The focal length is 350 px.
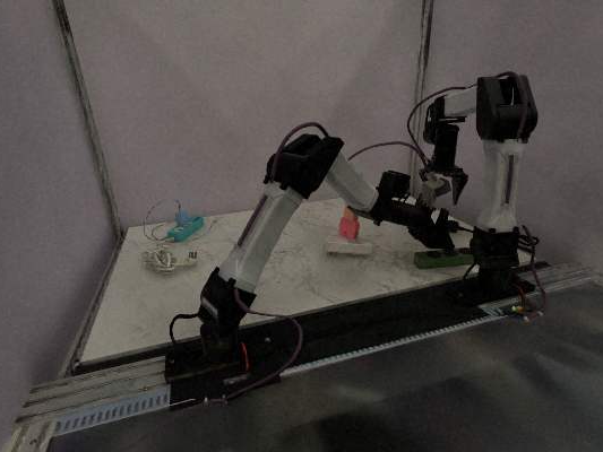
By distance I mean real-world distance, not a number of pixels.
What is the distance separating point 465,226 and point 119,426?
1.08m

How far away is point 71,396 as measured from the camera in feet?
1.96

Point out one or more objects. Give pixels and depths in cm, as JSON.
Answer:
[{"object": "teal socket", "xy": [192, 224], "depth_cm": 120.8}, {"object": "white coiled cord", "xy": [162, 270], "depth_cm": 93.3}]

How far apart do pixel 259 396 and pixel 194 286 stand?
402 millimetres

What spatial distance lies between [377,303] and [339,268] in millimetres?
164

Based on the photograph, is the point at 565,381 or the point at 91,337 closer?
the point at 565,381

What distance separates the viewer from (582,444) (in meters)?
0.47

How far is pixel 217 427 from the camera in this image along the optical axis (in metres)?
0.52

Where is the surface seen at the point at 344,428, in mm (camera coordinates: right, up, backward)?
(62, -293, -510)

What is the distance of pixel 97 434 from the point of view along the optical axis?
51.8 cm

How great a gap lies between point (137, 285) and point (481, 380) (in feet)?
2.61

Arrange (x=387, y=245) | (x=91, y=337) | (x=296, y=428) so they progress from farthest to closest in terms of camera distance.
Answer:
(x=387, y=245) → (x=91, y=337) → (x=296, y=428)

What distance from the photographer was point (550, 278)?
0.87 meters

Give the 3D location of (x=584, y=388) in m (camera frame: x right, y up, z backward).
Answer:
(0.446, -0.256, -0.558)

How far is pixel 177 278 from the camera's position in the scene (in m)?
0.93

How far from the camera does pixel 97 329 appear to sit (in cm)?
75.0

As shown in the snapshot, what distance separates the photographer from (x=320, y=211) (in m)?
1.36

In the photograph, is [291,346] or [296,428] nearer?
[296,428]
